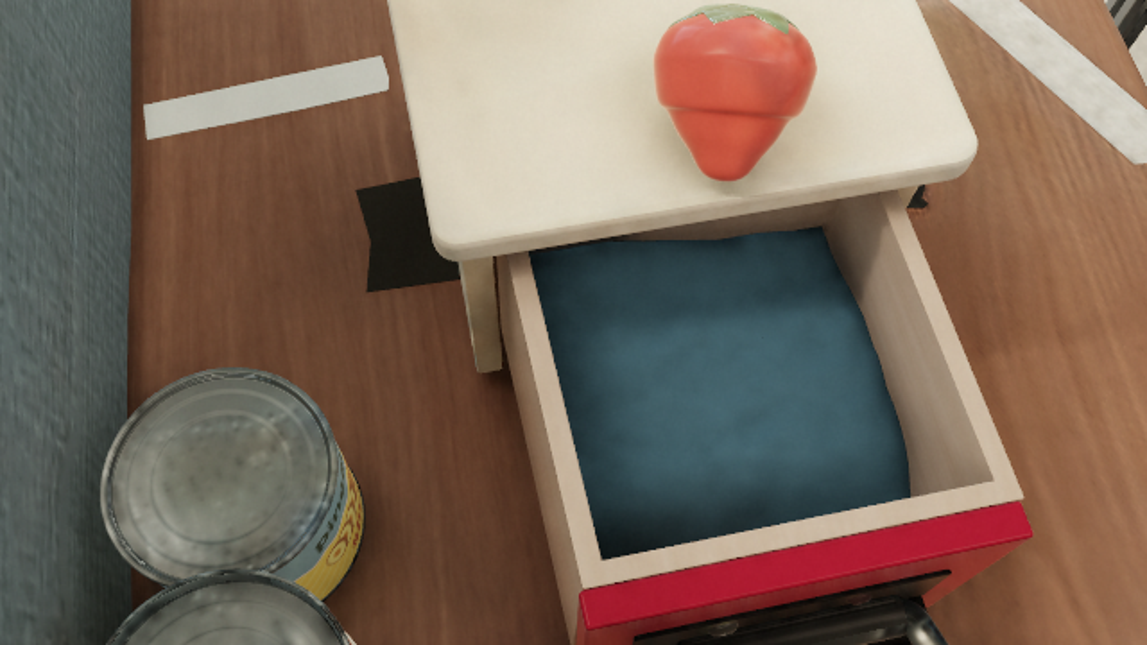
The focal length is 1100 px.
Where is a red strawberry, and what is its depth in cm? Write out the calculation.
Location: (767, 67)
Edges: (677, 131), (789, 19)
Apparent size = sqrt((789 - 677)^2 + (131 - 19)^2) = 158 px
True size ≈ 3.8 cm
Distance = focal length * true size / apparent size = 1100 * 3.8 / 158 = 26.5 cm
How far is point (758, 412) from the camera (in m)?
0.323
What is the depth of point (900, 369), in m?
0.318
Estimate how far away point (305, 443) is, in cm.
30.9
